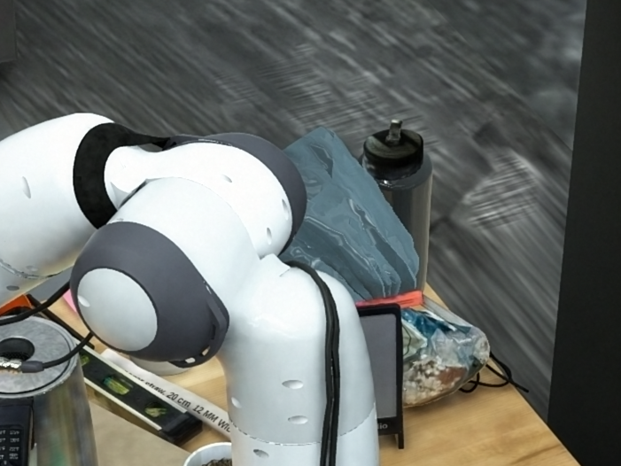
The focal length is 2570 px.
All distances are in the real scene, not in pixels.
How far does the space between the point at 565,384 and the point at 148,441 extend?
125.5 centimetres

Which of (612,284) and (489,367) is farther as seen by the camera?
(612,284)

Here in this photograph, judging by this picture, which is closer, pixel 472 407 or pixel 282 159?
pixel 282 159

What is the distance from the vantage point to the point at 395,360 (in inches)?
101.08

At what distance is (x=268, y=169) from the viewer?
6.262 feet

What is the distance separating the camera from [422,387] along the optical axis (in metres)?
2.656

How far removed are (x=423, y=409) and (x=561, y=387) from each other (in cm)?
111.8

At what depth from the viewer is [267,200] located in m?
1.891

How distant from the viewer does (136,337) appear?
1.819m

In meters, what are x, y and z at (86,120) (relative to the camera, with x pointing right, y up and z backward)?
(-0.166, 0.084, -1.901)

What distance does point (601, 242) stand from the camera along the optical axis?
11.580 ft

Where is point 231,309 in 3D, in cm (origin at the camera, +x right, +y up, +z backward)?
(-5.6, -5.5, -183.8)

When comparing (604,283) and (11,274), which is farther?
(604,283)

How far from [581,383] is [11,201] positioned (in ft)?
6.282

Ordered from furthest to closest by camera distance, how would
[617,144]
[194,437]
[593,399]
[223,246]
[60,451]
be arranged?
1. [593,399]
2. [617,144]
3. [194,437]
4. [60,451]
5. [223,246]

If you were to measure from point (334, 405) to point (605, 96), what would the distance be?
163.0 cm

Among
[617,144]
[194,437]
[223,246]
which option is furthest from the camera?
[617,144]

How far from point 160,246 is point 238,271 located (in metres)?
0.069

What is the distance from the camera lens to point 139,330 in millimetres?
1813

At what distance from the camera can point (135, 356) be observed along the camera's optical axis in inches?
72.49

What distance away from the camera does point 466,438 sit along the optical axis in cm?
264.1

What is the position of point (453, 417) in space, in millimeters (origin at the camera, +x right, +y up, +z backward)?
(148, -192, -2666)

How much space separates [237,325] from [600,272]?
1768 millimetres
